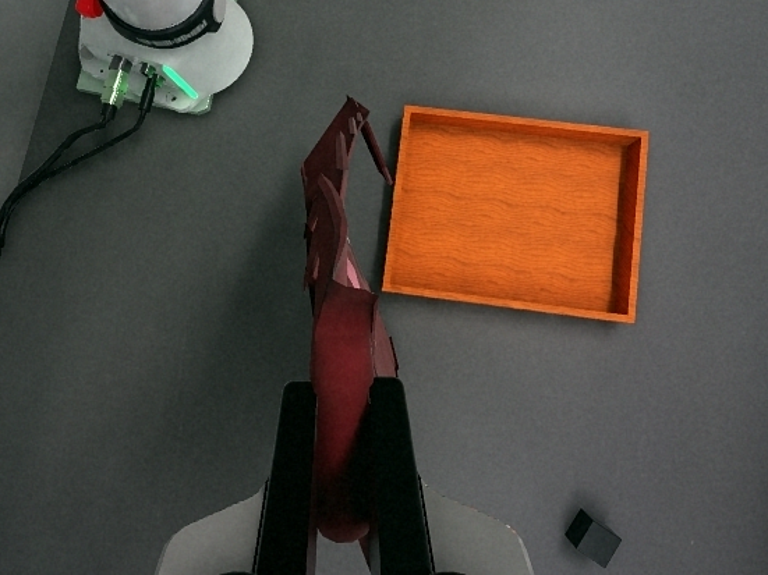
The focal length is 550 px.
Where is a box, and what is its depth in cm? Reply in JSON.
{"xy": [573, 258], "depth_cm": 66.3}
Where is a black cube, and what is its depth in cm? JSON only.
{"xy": [597, 533], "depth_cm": 59.7}
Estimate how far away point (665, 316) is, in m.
0.654
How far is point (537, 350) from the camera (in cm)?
65.7
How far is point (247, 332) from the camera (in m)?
0.677
